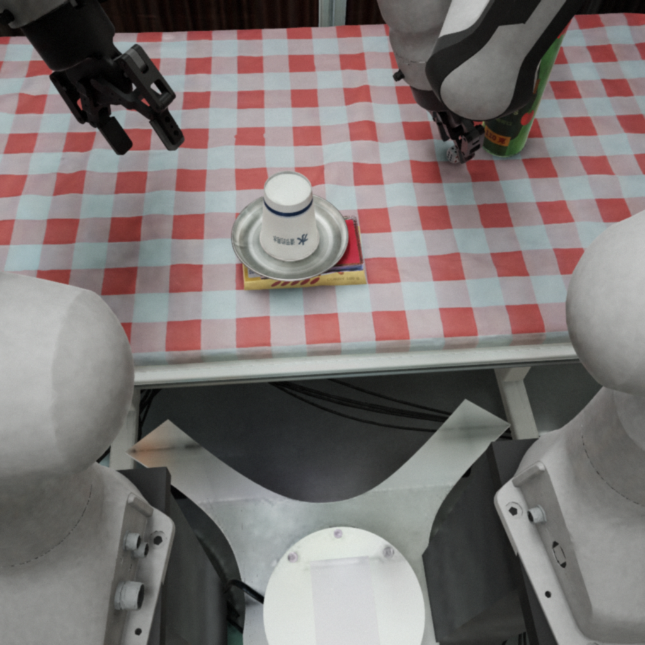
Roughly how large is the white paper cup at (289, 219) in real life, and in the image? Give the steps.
Physical span ≈ 10.5 cm
Opposite edges: (289, 170), (289, 261)
Span in the image = 261 - 170 = 91 px
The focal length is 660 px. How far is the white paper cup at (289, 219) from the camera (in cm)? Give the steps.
Depth = focal length × physical span / span in the image = 660 × 10.5 / 91 = 76.2 cm
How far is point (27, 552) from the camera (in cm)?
45.9
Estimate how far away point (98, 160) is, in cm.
89.8
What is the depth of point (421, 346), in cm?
76.5
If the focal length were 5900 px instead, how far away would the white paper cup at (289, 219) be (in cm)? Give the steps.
Depth = focal length × physical span / span in the image = 5900 × 10.5 / 91 = 680.8 cm
